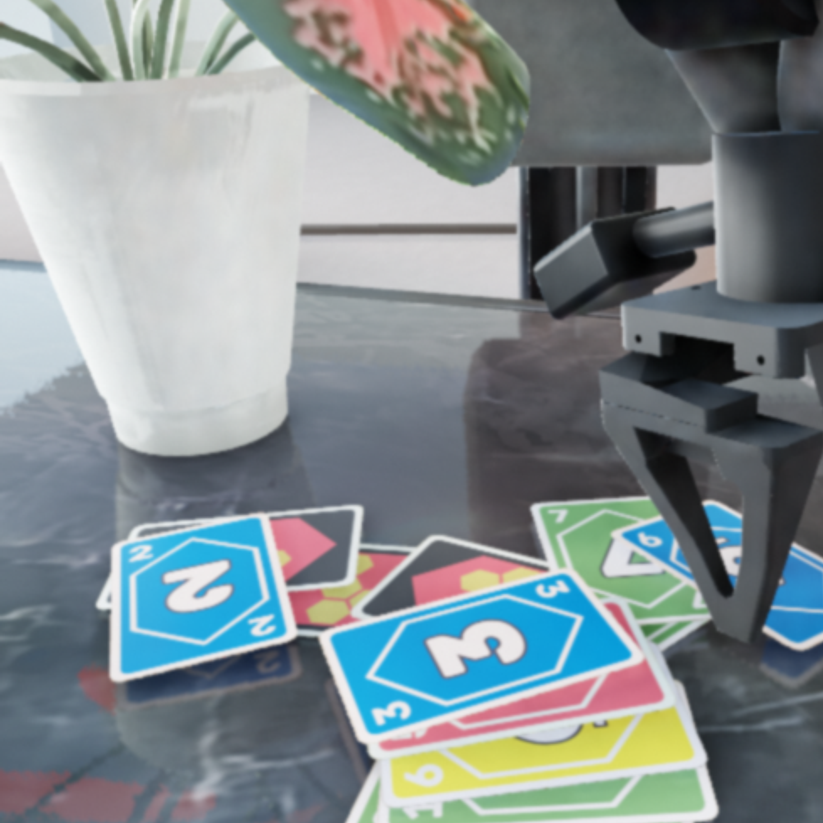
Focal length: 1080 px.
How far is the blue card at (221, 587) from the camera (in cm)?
34.4
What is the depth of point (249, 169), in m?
0.41
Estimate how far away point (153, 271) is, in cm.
41.6
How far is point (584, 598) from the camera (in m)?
0.35
